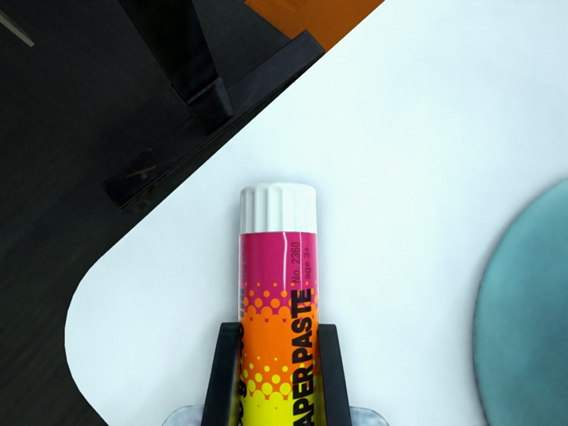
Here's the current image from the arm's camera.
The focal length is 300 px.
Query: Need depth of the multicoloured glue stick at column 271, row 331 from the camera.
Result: 96 millimetres
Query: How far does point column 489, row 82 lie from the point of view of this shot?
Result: 141 millimetres
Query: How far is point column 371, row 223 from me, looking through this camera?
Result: 132 millimetres
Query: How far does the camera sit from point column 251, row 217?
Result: 105 millimetres
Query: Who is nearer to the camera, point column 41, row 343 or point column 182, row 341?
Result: Point column 182, row 341
